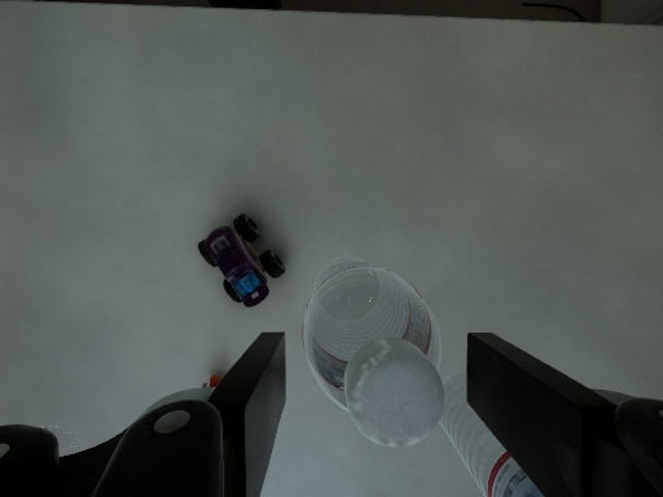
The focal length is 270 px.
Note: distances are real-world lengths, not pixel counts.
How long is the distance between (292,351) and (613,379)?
0.32 meters

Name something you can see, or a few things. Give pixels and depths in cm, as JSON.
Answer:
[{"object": "toy monster truck", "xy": [220, 250], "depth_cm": 22.6}]

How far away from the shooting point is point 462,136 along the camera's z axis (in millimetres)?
269

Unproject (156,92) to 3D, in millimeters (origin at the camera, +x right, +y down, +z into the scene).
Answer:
(-172, -153, 268)

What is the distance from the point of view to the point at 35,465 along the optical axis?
31 mm

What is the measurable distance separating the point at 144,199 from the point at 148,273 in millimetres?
73

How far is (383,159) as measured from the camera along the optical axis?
10.60 inches

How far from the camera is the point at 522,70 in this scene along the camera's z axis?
0.27 meters

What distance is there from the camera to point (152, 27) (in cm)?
26.7

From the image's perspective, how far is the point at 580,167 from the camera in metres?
0.27

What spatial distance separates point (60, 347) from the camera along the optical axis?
0.27 meters

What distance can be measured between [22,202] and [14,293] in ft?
0.29

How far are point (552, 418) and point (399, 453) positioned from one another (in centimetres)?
28.6

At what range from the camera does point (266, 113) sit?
0.880 feet

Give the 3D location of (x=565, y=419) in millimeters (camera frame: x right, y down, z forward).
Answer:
(40, 29, 46)
